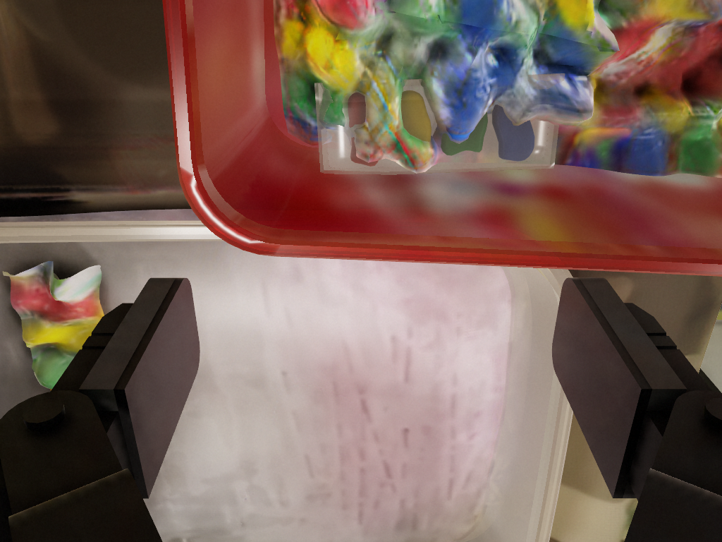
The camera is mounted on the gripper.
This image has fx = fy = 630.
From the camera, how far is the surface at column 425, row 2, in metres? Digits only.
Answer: 0.163
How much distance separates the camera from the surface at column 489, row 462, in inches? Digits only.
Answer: 10.7
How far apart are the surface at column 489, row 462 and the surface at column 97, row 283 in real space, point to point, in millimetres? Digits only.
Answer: 175
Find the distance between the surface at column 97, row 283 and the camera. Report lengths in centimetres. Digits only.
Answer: 22.4
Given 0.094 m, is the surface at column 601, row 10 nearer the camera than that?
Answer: No
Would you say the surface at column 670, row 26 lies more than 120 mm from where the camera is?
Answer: Yes
